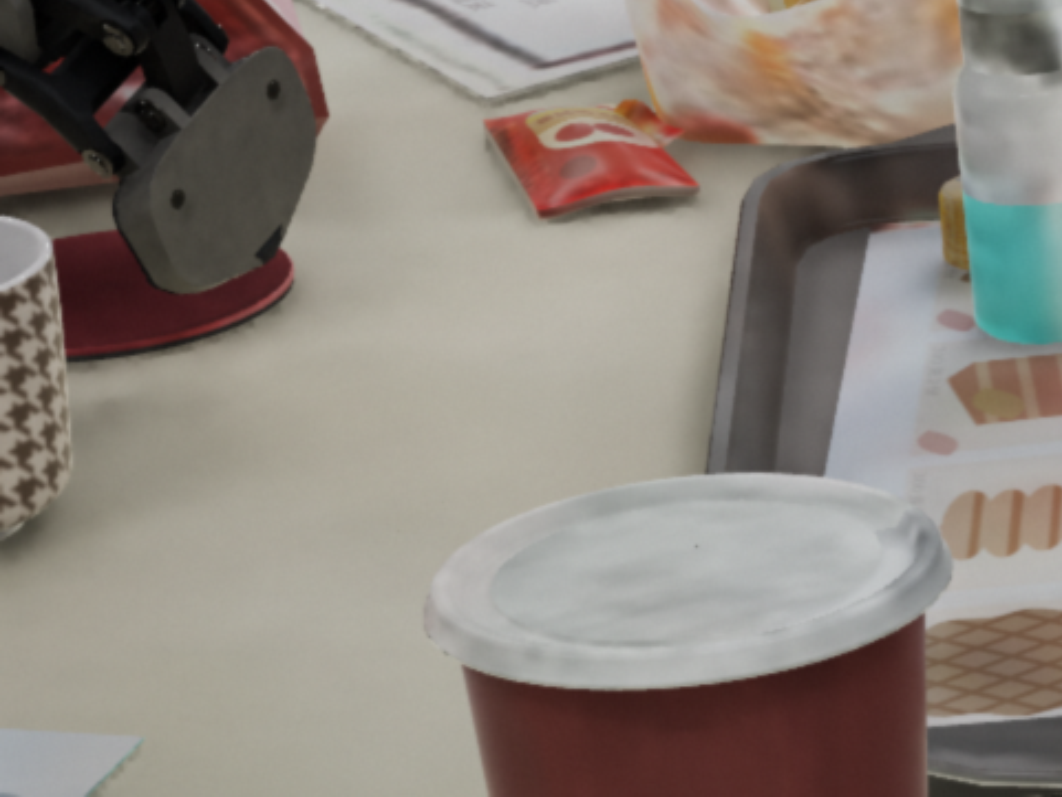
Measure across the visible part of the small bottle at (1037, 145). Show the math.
Actual size ≈ 7.7 cm
Endpoints: (1025, 13), (1057, 341)
Size in pixels = √((1057 - 1025)² + (341 - 13)²) = 330 px
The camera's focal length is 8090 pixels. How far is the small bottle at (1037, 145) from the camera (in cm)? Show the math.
Depth = focal length × actual size / size in pixels = 8090 × 7.7 / 330 = 188.8 cm
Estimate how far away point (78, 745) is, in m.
1.670
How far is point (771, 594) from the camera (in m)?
1.374
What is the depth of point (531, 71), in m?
2.108
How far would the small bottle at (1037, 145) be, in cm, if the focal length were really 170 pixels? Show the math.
Depth = focal length × actual size / size in pixels = 170 × 7.7 / 330 = 4.0 cm
